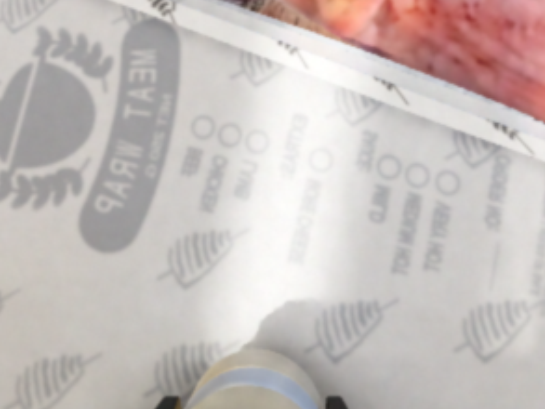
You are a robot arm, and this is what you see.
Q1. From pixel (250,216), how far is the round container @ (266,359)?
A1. Best guess: 40 millimetres.

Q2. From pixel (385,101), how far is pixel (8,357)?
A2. Best guess: 145 millimetres.

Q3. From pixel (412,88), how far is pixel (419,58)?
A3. Best guess: 26 millimetres.

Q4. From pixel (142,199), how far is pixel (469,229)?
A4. Best guess: 106 millimetres.

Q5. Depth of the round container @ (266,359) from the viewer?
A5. About 106 millimetres.

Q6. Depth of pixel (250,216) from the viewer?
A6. I'd estimate 118 millimetres.

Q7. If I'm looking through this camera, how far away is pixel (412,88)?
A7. It's about 114 millimetres away.

